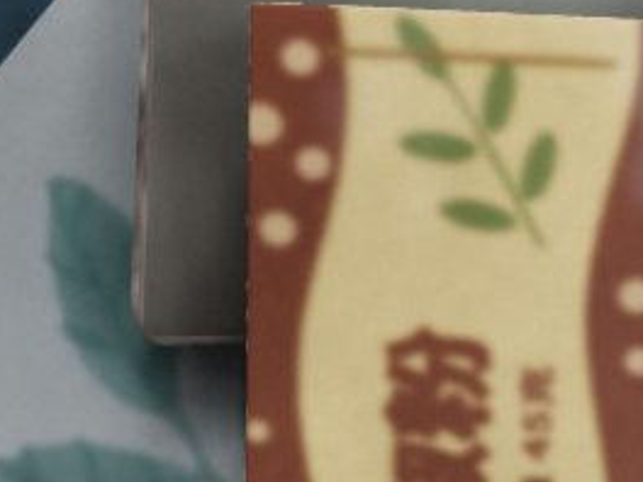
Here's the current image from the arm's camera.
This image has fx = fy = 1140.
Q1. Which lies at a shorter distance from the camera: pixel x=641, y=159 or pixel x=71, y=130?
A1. pixel x=641, y=159

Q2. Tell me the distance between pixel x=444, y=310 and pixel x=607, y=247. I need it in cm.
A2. around 2.3 centimeters

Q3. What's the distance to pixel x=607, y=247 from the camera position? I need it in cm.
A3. around 14.3 centimeters

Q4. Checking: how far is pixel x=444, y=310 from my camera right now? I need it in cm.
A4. around 14.8 centimeters

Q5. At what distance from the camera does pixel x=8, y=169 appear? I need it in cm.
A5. around 19.6 centimeters

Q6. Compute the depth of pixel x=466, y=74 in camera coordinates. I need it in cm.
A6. around 14.1 centimeters

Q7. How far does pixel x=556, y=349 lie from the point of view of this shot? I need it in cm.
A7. around 14.7 centimeters

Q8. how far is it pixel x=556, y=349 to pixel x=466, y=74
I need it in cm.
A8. around 3.8 centimeters

